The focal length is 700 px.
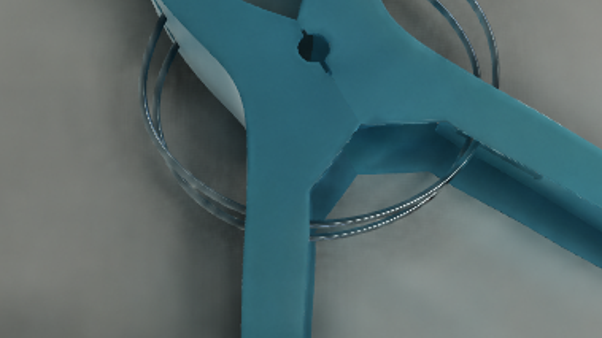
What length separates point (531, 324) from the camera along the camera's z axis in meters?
0.111

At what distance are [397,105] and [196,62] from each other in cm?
3.8

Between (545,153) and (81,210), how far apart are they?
7.7 cm

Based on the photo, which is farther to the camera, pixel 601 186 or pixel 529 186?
pixel 529 186

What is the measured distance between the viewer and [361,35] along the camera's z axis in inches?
4.15

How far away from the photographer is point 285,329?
0.302ft

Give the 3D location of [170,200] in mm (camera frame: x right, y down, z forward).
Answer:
(-22, 5, 123)

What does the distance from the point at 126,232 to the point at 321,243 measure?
0.033 metres

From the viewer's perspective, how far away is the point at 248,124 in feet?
0.333

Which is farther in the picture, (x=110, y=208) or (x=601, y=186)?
(x=110, y=208)

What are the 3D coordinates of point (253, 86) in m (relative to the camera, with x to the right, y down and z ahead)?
(-0.007, -0.012, 0.104)

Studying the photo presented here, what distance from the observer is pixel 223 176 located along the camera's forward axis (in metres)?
0.123

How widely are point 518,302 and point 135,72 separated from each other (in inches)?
3.10

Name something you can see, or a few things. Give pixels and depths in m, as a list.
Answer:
- blue clamp (288, 99): 0.103 m

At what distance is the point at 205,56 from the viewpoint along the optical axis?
11.0 centimetres

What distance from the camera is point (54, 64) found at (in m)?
0.133

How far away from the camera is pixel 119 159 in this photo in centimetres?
12.6
